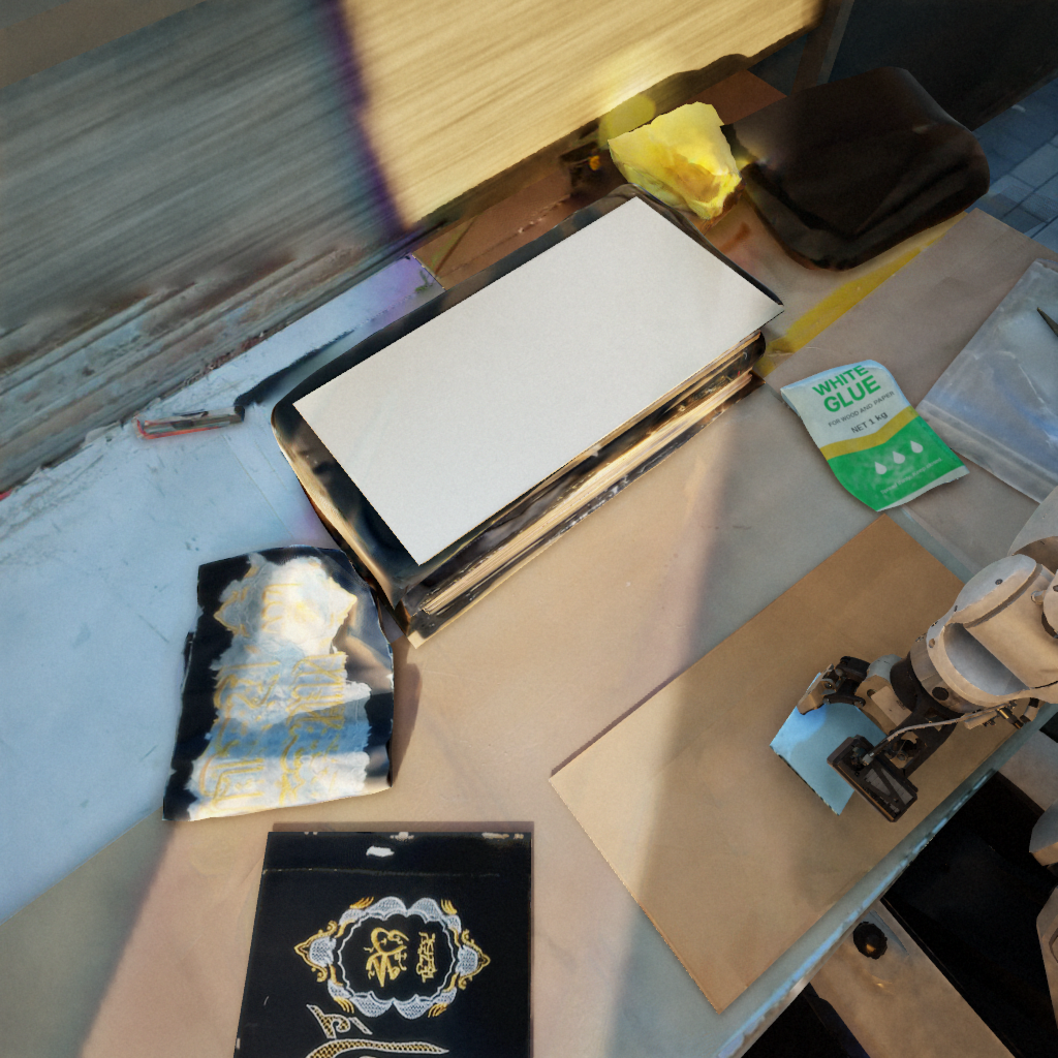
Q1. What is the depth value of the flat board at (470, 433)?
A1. 832 mm.

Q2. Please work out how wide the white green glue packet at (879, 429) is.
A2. 140 mm.

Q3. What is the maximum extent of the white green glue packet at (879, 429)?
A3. 209 mm.

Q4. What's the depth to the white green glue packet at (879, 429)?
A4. 967 mm.

